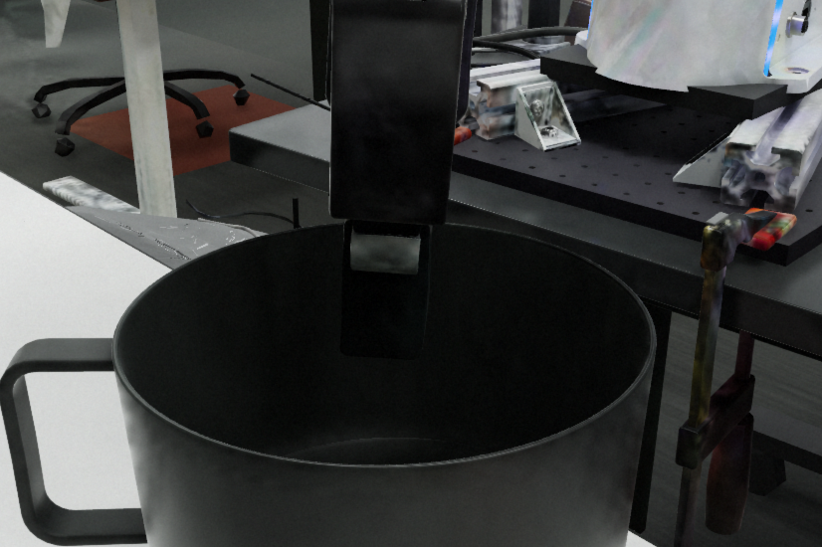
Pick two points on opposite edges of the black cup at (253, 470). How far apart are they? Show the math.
Actual size ~ 15.0 cm
Edge pixels: (6, 433), (628, 528)
Size in pixels = sqrt((628 - 6)**2 + (528 - 433)**2) = 629 px
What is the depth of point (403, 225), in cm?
29.6
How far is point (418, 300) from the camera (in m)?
0.317
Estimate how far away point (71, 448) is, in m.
0.409
